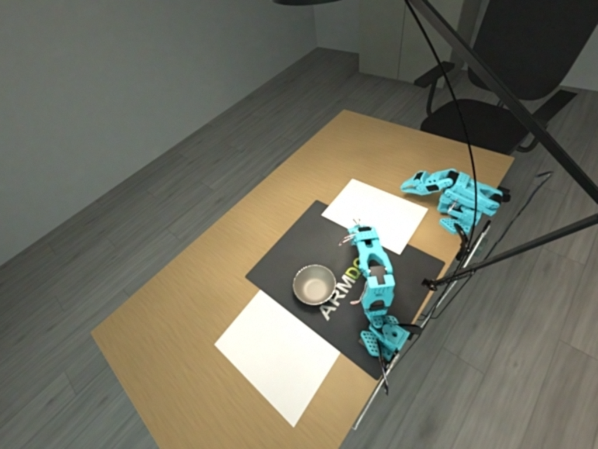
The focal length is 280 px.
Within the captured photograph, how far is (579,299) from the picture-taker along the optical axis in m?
1.373

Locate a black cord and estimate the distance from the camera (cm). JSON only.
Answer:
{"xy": [525, 205], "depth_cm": 62.9}

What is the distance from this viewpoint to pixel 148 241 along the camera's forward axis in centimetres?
208.8

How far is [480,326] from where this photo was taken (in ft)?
4.501

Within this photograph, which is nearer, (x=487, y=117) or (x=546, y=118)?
(x=546, y=118)

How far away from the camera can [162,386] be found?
2.439ft

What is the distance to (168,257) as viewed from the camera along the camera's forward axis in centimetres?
196.1

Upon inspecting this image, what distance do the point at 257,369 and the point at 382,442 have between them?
824mm

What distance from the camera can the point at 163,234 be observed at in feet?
6.894

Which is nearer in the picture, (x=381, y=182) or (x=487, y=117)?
(x=381, y=182)

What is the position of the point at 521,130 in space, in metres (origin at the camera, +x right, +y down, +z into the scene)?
(1.158, -0.487, 1.461)

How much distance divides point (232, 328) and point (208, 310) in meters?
0.102

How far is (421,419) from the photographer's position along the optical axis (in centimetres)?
119.4

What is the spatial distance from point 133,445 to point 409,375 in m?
1.327

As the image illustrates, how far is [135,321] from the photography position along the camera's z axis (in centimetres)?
87.4

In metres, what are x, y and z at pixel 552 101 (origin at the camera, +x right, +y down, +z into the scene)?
(1.115, -0.540, 1.235)

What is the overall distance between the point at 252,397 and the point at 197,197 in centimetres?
186.1

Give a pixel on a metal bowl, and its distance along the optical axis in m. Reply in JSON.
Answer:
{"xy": [318, 287], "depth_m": 0.837}

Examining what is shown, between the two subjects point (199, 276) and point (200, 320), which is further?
point (199, 276)
